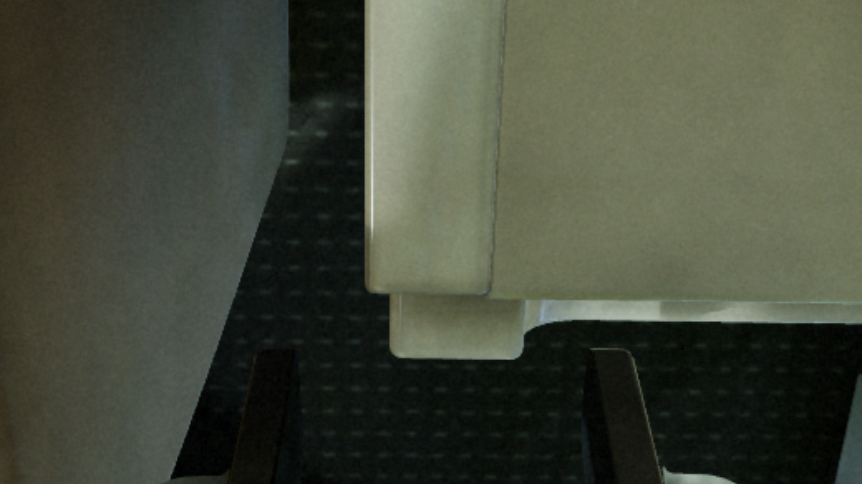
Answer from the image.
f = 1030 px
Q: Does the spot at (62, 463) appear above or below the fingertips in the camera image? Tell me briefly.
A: The spot at (62, 463) appears below the fingertips in the camera image.
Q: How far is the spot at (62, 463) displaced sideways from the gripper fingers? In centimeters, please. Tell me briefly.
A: Around 9.2 centimetres to the left.
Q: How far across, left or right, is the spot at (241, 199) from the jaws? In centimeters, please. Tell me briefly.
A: Looks like 9.8 centimetres to the left.
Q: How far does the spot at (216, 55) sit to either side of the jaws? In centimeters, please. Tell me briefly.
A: It's 9.4 centimetres to the left.
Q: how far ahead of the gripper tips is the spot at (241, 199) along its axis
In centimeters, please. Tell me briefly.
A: 34.2 centimetres along the approach axis.
